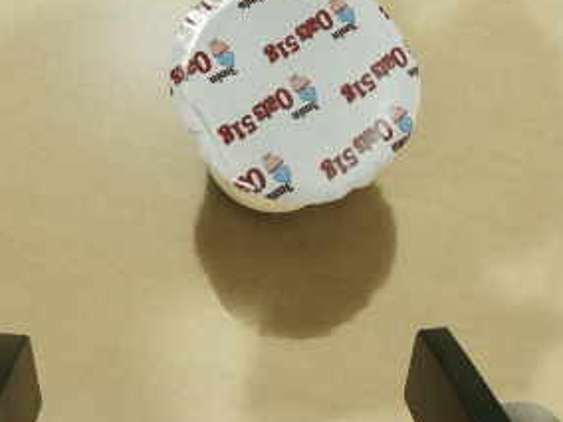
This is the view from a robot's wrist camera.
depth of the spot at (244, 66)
about 20.5 cm

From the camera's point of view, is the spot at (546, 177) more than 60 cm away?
no

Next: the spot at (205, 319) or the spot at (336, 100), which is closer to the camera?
the spot at (336, 100)

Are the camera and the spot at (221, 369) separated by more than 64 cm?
no

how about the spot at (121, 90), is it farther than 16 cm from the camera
yes

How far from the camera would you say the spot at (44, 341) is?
about 25.2 cm

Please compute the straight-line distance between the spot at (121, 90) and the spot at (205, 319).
about 12.8 cm

